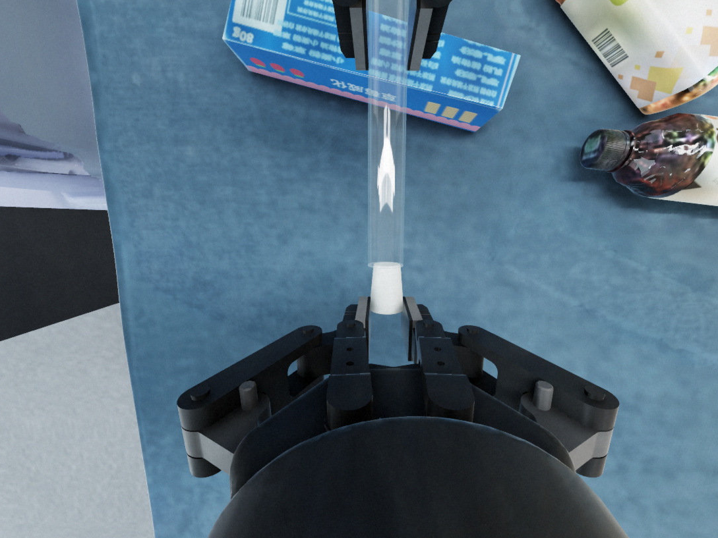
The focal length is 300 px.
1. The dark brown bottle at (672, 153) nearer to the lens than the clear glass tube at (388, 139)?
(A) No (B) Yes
A
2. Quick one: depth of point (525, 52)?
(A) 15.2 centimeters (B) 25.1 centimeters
B
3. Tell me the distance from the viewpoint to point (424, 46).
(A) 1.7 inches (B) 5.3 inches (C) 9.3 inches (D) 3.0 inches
B
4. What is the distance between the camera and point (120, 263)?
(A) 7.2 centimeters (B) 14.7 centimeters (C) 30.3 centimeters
C
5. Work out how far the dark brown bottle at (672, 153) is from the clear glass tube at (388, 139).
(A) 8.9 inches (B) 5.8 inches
A
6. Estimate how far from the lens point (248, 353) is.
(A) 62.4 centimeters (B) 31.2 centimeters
B
